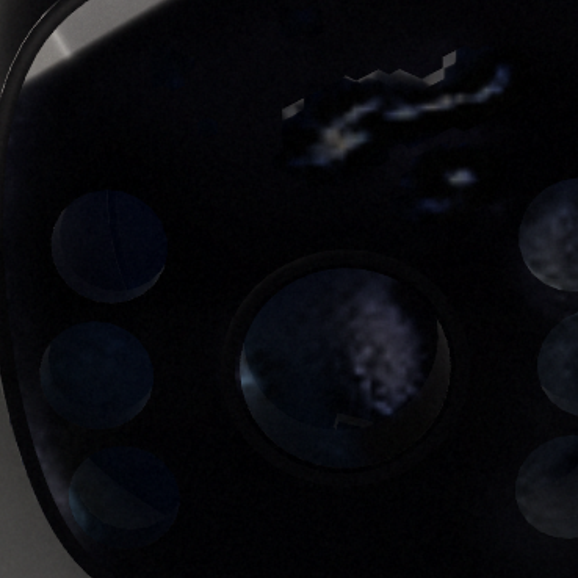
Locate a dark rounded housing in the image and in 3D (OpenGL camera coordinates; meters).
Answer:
(393, 267), at (0.010, 0.002, -0.104)

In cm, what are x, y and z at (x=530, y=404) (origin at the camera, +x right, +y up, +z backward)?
(2.4, -1.1, -10.8)

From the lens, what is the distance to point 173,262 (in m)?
0.104

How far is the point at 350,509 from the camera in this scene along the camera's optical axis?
11.1 cm

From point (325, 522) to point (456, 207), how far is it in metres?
0.035

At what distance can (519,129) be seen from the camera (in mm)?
101

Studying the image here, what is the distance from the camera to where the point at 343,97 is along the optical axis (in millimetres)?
99

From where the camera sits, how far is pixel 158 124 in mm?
100

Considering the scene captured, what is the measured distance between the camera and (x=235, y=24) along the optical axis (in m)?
0.098

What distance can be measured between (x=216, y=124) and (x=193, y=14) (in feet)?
0.034

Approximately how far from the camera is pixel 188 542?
0.112 meters

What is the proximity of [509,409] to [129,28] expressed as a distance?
52mm

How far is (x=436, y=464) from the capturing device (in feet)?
0.361

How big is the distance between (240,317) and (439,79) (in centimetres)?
3.0

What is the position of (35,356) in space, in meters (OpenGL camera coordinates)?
(-0.025, -0.006, -0.107)
